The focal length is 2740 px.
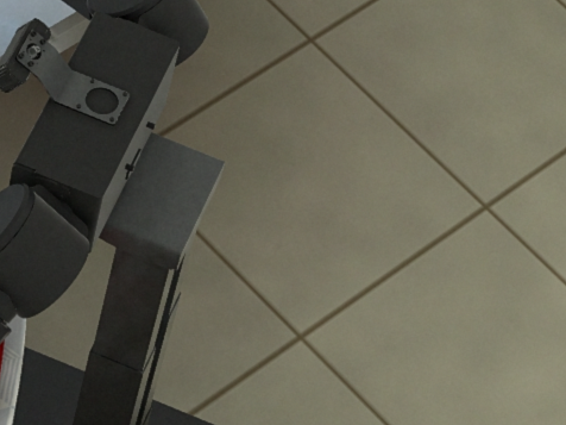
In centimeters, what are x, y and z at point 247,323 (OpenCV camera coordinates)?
(-5.9, 18.8, 465.4)

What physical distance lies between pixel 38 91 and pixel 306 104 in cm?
48.5

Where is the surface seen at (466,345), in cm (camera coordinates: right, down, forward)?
(31.4, 22.8, 470.9)

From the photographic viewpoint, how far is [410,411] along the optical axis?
15.130 feet

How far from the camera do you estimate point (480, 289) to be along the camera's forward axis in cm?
478.2

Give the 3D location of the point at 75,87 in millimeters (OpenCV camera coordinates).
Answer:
(-246, -148, 3241)

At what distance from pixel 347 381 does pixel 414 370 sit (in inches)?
4.75

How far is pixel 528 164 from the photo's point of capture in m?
4.961

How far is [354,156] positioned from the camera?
490.1 centimetres

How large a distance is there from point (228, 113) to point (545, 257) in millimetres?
617

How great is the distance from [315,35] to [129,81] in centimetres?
180.6

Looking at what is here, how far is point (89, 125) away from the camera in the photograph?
10.553ft

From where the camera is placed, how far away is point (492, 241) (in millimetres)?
4848

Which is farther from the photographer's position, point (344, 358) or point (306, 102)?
point (306, 102)

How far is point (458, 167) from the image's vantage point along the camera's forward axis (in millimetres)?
4929

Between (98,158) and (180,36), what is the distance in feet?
0.825

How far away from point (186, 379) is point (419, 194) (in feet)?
1.953

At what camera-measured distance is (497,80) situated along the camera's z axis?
506.2cm

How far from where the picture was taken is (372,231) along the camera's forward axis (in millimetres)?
4813
